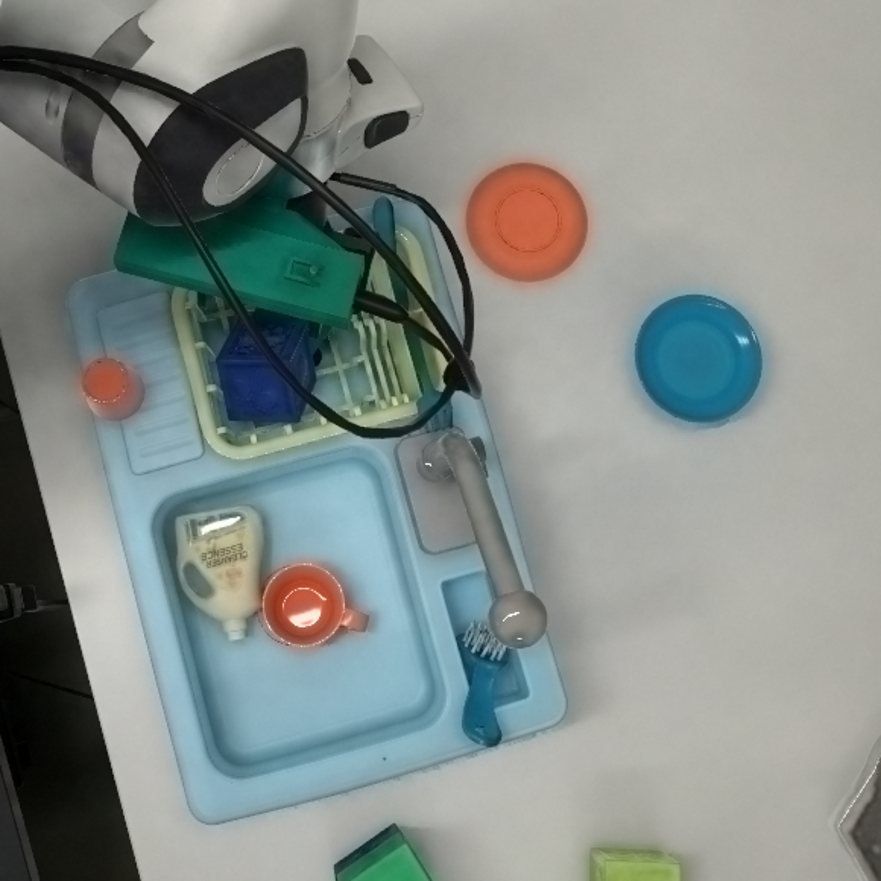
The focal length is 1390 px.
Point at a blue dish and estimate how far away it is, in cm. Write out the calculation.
Position in the image: (684, 342)
Opposite edges: (634, 359), (762, 359)
Apparent size = 762 - 634 = 128 px
True size ~ 9.8 cm
Depth = focal length * true size / apparent size = 1390 * 9.8 / 128 = 106.4 cm
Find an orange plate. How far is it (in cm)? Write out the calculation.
Position in the image: (523, 239)
Opposite edges: (464, 222), (587, 222)
Apparent size = 587 - 464 = 123 px
True size ~ 9.8 cm
Depth = focal length * true size / apparent size = 1390 * 9.8 / 123 = 110.7 cm
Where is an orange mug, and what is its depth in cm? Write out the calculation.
Position in the image: (315, 617)
Opposite edges: (263, 615), (343, 594)
Apparent size = sqrt((343 - 263)**2 + (615 - 594)**2) = 83 px
True size ~ 5.8 cm
Depth = focal length * true size / apparent size = 1390 * 5.8 / 83 = 97.1 cm
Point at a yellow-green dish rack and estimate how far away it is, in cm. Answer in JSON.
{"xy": [269, 444], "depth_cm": 96.4}
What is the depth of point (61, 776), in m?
1.647
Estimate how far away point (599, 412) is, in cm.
108.8
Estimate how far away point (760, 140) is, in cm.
113.3
